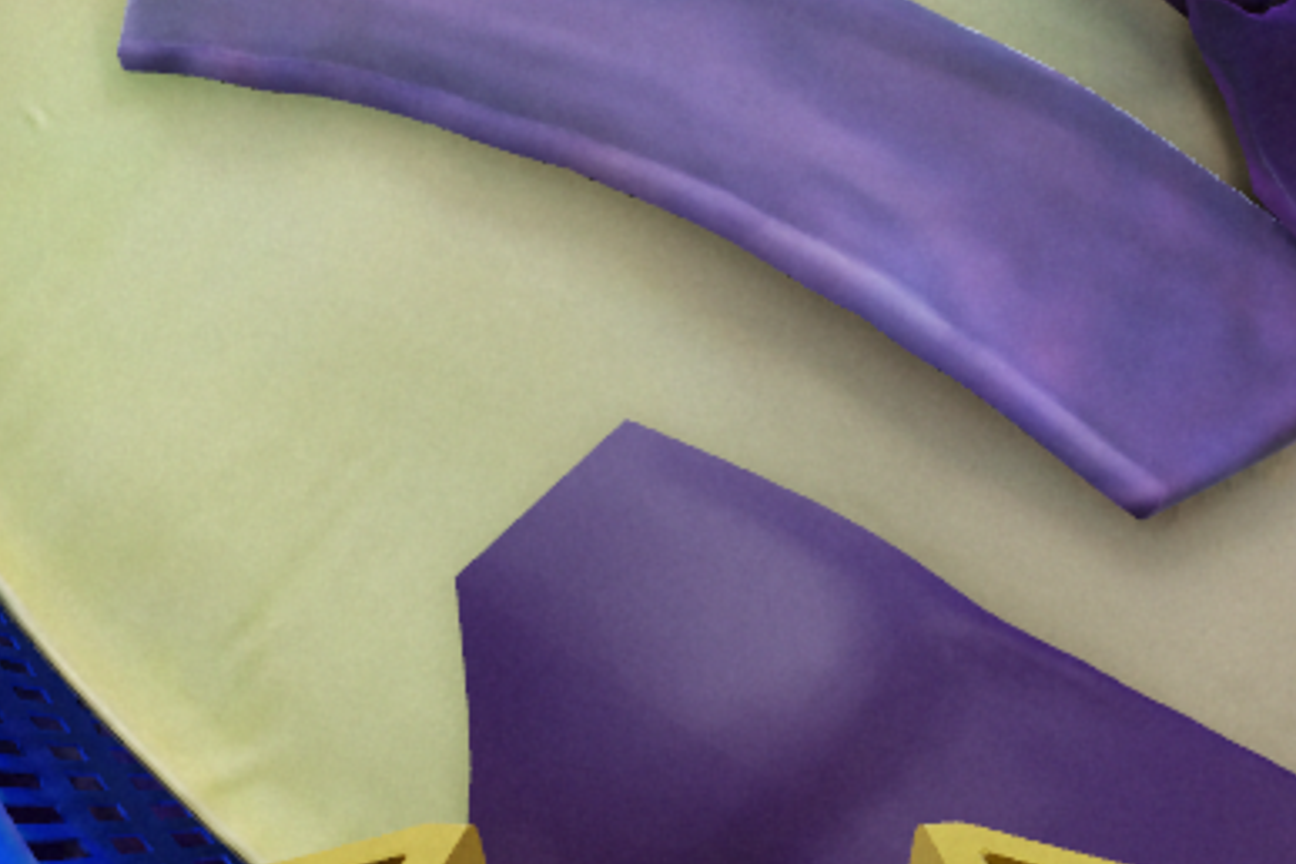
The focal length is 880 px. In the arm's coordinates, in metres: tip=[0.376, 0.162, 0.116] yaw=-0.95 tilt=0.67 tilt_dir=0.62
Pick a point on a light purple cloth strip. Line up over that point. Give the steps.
Light purple cloth strip: at (460, 35)
Where the gripper would land: (703, 776)
Offset right in the picture ≈ -0.076 m
Offset up in the picture ≈ 0.210 m
Picture right, in the arm's axes = (cos(yaw), sin(yaw)) = (cos(-0.95), sin(-0.95)) = (0.582, -0.813)
Picture up, in the arm's axes = (-sin(yaw), cos(yaw)) = (0.813, 0.582)
Move = offset right * picture right + offset up * picture up = -0.076 * (0.582, -0.813) + 0.210 * (0.813, 0.582) = (0.126, 0.184) m
New position = tip + move = (0.376, 0.162) + (0.126, 0.184) = (0.502, 0.346) m
Distance to move = sqrt(0.126^2 + 0.184^2) = 0.223 m
Lined up before moving (within 0.02 m)? 0.223 >= 0.02, so no
